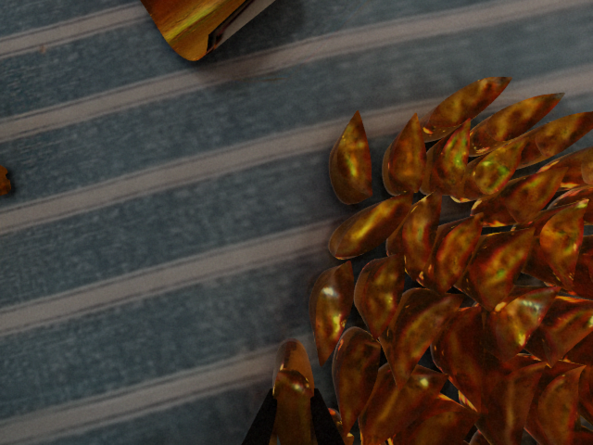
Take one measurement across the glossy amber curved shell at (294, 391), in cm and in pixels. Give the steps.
Real span: about 1.8 cm
Edges: (273, 391), (314, 391)
Span in the image = 314 - 273 = 41 px
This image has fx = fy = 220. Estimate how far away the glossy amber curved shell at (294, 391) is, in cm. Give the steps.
Depth = focal length * real span / span in the image = 220 * 1.8 / 41 = 9.7 cm
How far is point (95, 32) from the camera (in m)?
0.189
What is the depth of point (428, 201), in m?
0.137
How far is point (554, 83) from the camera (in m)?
0.174
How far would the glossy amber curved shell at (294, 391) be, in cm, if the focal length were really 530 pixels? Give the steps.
Depth = focal length * real span / span in the image = 530 * 1.8 / 41 = 23.3 cm
